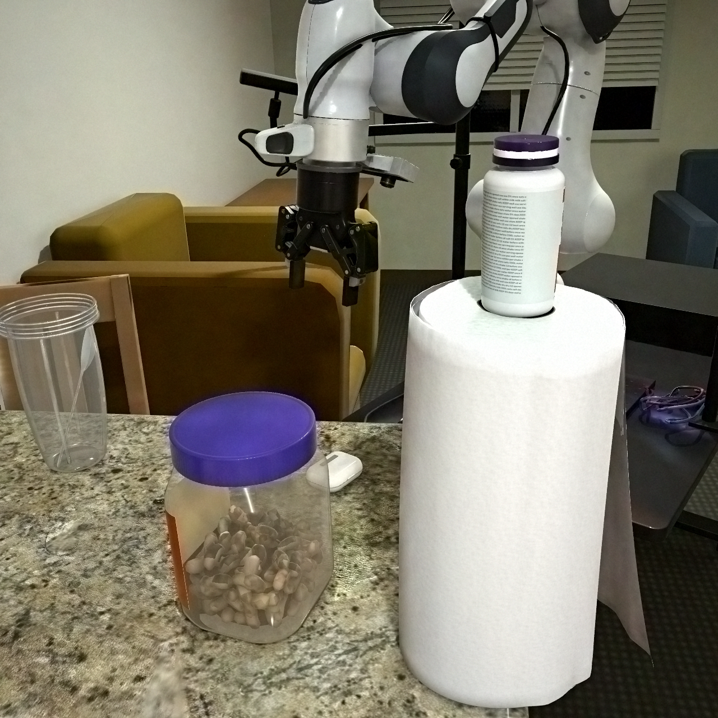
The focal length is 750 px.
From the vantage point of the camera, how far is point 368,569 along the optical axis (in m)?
0.677

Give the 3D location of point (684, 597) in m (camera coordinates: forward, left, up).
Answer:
(2.020, -0.880, -0.646)

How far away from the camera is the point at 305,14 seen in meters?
0.807

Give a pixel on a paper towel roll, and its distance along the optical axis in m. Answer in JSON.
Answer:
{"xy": [506, 548], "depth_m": 0.479}

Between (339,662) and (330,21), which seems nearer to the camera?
(339,662)

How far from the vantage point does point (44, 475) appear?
33.30 inches

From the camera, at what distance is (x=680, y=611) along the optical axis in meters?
1.974

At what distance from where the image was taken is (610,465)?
1.816ft

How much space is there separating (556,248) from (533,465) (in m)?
0.133

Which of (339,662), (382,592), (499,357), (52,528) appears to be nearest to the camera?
(499,357)

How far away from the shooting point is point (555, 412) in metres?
0.438

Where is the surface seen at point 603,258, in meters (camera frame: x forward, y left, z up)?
(2.081, -0.681, 0.279)

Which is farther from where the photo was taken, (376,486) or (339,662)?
(376,486)

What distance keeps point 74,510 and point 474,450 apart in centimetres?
50.0

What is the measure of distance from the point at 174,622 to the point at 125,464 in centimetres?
28.5

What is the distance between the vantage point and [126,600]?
2.128 ft

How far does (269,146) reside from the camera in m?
0.839

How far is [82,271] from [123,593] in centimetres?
137.1

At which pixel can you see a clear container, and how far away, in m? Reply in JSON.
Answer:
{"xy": [48, 330], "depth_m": 0.763}

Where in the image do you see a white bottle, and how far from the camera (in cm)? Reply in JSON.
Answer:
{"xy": [524, 202], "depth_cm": 43.4}
